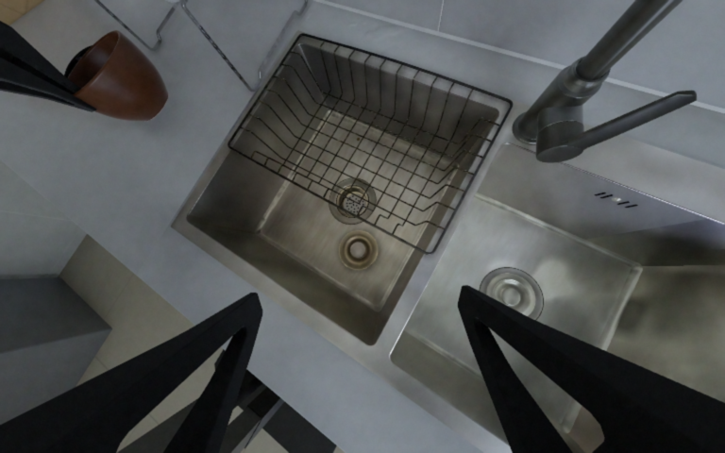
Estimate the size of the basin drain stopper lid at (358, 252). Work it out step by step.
True size ≈ 8.6 cm
Edge pixels: (358, 230), (358, 269)
Size in pixels = 269 − 230 = 39 px
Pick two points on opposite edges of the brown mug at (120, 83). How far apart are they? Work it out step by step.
True size ≈ 9.1 cm
Edge pixels: (96, 108), (147, 57)
Size in pixels = √((147 − 96)² + (108 − 57)²) = 72 px
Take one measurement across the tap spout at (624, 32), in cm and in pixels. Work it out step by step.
True size ≈ 2.4 cm
Edge pixels: (615, 22), (636, 44)
Size in pixels = √((636 − 615)² + (44 − 22)²) = 30 px
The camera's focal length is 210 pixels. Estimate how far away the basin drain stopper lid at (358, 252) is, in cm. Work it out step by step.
Distance from the camera = focal length × true size / size in pixels = 210 × 8.6 / 39 = 46.3 cm
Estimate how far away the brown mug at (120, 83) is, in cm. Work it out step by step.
Distance from the camera = focal length × true size / size in pixels = 210 × 9.1 / 72 = 26.5 cm
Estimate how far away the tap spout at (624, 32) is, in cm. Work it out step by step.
Distance from the camera = focal length × true size / size in pixels = 210 × 2.4 / 30 = 16.8 cm
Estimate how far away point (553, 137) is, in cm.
23.0
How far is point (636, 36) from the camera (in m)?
0.166
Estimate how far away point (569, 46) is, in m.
0.283
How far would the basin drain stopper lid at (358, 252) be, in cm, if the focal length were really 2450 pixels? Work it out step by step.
Distance from the camera = focal length × true size / size in pixels = 2450 × 8.6 / 39 = 540.3 cm
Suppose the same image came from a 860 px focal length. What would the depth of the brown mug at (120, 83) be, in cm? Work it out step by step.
Distance from the camera = focal length × true size / size in pixels = 860 × 9.1 / 72 = 108.7 cm
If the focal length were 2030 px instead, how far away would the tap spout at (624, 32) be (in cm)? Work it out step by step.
Distance from the camera = focal length × true size / size in pixels = 2030 × 2.4 / 30 = 162.4 cm
